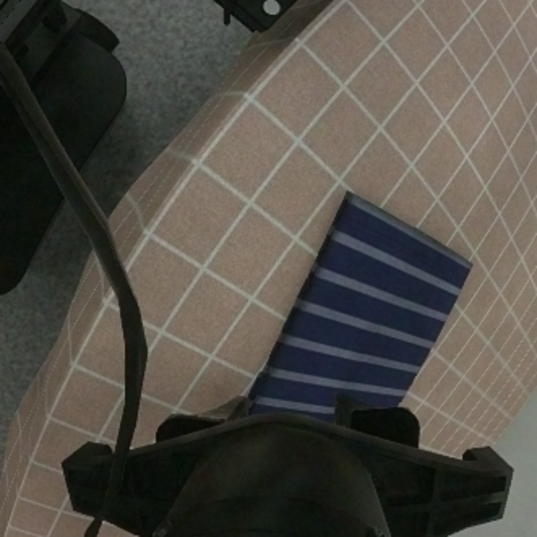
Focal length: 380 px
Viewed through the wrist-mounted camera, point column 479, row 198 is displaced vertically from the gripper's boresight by 5.5 inches up.
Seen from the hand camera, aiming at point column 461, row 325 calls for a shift up.
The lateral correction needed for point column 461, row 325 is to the right.
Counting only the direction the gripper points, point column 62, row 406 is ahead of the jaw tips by 0.6 inches.
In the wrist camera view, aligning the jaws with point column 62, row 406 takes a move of 5.9 inches to the left and 0.5 inches down.
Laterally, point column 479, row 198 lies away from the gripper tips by 6.3 inches to the right.
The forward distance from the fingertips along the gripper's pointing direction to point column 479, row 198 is 4.7 inches.
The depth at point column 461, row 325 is 14.0 inches.
